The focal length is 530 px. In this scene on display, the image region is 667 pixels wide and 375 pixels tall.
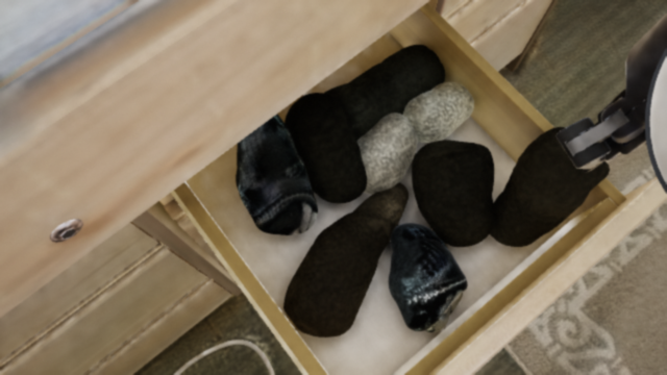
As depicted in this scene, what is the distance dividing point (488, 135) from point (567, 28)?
0.874 metres

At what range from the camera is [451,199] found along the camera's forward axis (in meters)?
0.522

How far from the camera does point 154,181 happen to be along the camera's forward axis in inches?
11.02

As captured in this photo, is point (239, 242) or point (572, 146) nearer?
point (572, 146)

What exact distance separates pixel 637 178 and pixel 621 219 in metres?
0.828

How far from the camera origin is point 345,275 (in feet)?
1.648

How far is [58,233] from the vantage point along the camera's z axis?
25.2cm

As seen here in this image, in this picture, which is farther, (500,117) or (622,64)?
(622,64)

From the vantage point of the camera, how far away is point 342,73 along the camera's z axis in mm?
639

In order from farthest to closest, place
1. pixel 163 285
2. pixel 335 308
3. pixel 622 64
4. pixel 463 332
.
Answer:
1. pixel 622 64
2. pixel 163 285
3. pixel 335 308
4. pixel 463 332

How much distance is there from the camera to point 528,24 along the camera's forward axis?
1040 mm

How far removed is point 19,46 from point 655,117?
0.217 m

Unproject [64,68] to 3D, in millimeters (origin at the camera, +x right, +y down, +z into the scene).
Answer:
(-104, -46, 204)

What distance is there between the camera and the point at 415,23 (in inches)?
23.42

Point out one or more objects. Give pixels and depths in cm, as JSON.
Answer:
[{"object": "dark sock", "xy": [272, 200], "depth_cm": 51.6}]

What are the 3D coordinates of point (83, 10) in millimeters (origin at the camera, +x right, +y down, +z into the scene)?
(-96, -68, 202)

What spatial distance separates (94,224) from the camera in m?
0.271

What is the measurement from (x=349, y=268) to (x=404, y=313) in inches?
2.87
